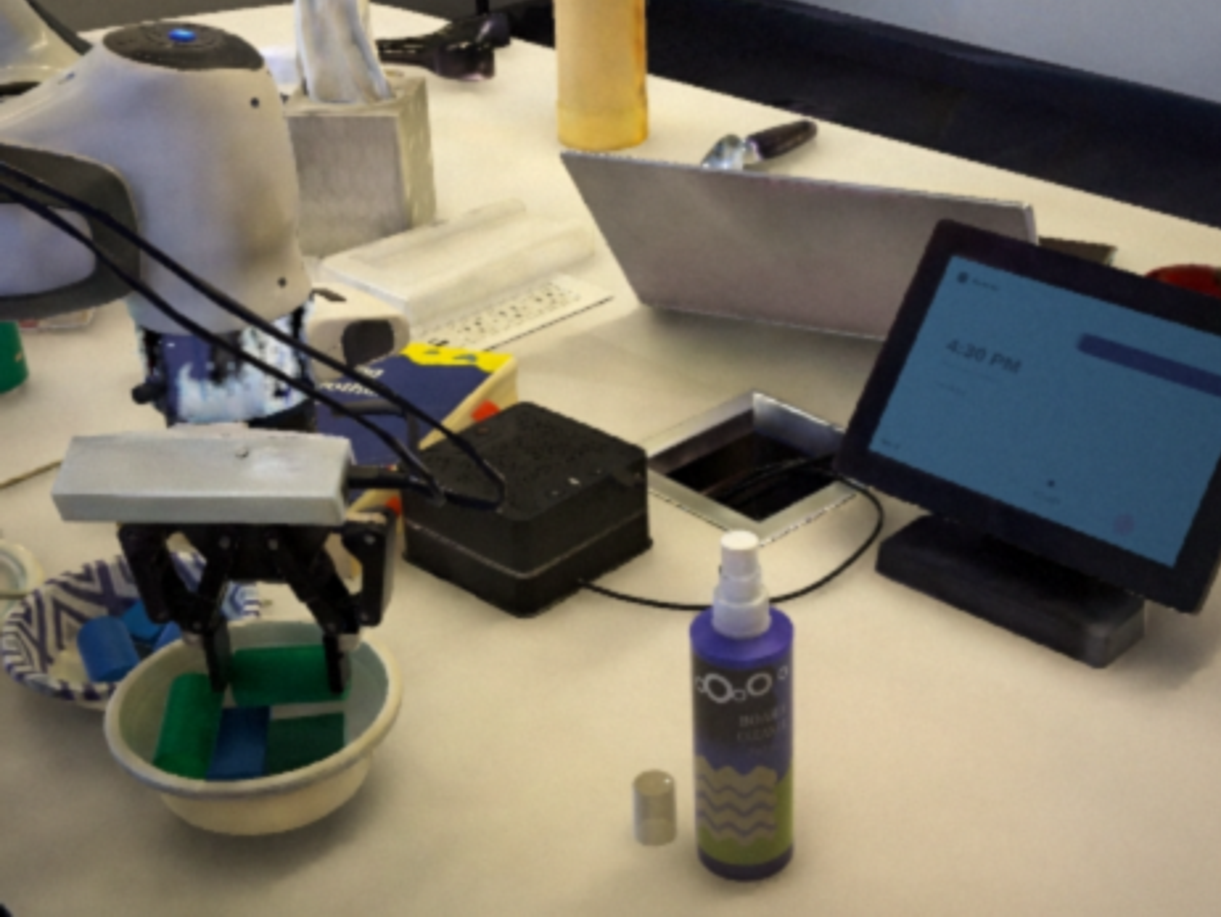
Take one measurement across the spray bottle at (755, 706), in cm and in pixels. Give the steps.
Physical size ≈ 5.0 cm
Opposite edges: (692, 708), (795, 705)
Apparent size = √((795 - 692)² + (708 - 705)²) = 103 px
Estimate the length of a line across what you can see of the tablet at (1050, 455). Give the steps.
Physical size ≈ 22.6 cm
Opposite edges: (981, 618), (1129, 272)
Apparent size = √((1129 - 981)² + (618 - 272)²) = 376 px
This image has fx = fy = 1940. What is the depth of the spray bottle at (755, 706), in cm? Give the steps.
Depth = focal length · physical size / apparent size = 1940 · 5.0 / 103 = 94.2 cm
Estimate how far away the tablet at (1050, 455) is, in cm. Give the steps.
Depth = focal length · physical size / apparent size = 1940 · 22.6 / 376 = 116.6 cm
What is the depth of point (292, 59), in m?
2.155
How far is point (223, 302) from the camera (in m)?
0.786
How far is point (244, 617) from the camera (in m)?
1.136
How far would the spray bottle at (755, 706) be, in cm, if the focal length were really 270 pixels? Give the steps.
Depth = focal length · physical size / apparent size = 270 · 5.0 / 103 = 13.1 cm
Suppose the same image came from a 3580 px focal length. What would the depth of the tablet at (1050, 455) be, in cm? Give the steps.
Depth = focal length · physical size / apparent size = 3580 · 22.6 / 376 = 215.2 cm
